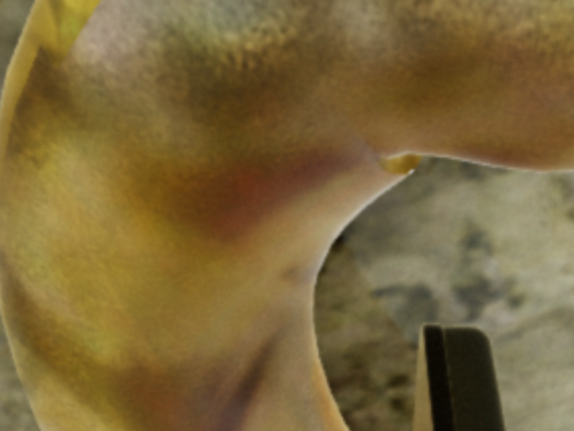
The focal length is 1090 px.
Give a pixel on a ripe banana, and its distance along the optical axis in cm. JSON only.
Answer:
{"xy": [395, 5], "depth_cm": 7.5}

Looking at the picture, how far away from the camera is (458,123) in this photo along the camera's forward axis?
8.2 centimetres

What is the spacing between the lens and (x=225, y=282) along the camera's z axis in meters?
0.10

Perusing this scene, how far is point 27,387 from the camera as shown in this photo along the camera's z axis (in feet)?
0.39

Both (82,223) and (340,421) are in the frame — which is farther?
(340,421)

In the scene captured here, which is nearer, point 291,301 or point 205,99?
point 205,99

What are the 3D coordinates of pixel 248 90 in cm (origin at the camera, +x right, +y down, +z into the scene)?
(-0.3, -0.9, 8.0)

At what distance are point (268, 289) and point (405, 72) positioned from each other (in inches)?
1.30

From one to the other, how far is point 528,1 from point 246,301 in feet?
0.14

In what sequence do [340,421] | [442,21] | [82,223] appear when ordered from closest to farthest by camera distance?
[442,21] → [82,223] → [340,421]

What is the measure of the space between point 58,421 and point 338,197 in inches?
1.75

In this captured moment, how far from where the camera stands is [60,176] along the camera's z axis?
9.4 centimetres

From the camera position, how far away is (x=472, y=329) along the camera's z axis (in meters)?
0.11

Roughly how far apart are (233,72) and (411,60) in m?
0.01

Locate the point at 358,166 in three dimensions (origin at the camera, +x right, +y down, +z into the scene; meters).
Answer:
(0.006, -0.004, 0.088)

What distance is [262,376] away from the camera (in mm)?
113

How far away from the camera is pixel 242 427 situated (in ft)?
0.38

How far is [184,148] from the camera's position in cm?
8.5
